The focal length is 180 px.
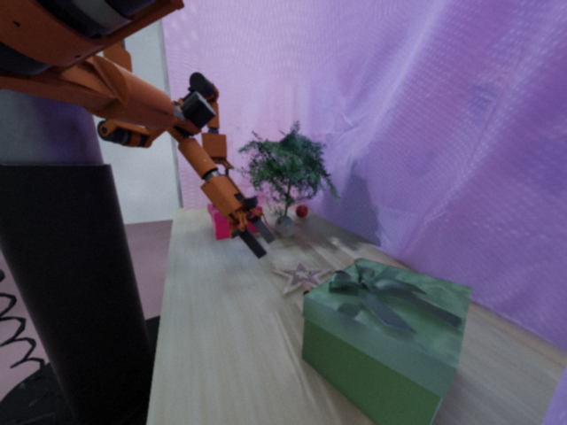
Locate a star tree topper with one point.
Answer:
(305, 274)

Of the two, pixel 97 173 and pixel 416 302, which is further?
pixel 97 173

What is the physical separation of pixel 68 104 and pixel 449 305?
0.591 metres

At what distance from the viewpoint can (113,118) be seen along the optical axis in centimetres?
20.3

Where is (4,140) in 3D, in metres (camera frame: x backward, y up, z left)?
(-0.249, 0.100, 0.386)

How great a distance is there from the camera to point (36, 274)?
0.294m

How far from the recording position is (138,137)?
610 mm

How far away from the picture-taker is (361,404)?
19.1 cm

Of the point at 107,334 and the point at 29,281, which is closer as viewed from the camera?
the point at 29,281

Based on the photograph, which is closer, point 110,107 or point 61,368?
point 110,107

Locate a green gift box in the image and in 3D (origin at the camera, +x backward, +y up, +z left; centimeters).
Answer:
(381,359), at (-16.4, -13.5, -8.9)

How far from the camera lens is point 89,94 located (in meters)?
0.166

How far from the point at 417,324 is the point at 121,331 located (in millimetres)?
550

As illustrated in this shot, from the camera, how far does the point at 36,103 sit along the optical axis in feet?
0.846

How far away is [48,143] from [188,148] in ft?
0.625

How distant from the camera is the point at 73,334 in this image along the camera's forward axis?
33.5 cm

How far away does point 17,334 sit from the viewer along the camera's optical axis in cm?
34.7

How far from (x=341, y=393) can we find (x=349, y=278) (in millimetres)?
130

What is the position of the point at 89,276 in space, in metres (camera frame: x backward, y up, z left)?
(-0.331, -0.118, 0.356)
